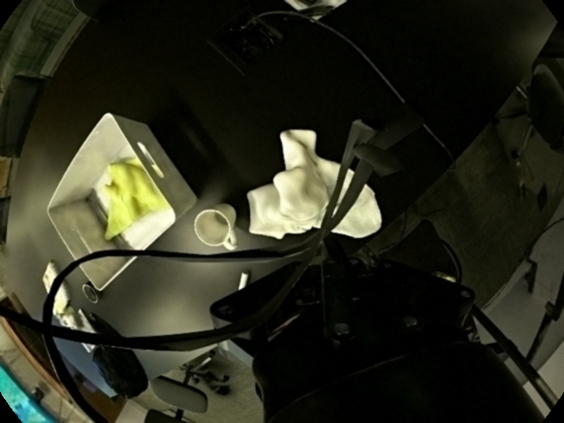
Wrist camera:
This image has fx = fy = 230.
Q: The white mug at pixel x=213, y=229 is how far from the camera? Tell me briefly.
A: 542 millimetres, roughly.
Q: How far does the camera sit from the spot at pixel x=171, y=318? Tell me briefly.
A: It's about 681 millimetres away.
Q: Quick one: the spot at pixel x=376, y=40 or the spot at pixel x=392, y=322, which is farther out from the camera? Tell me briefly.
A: The spot at pixel x=376, y=40 is the farther one.
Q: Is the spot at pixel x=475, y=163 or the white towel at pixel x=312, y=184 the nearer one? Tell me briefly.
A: Looks like the white towel at pixel x=312, y=184.
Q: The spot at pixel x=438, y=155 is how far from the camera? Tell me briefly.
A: 521 millimetres.
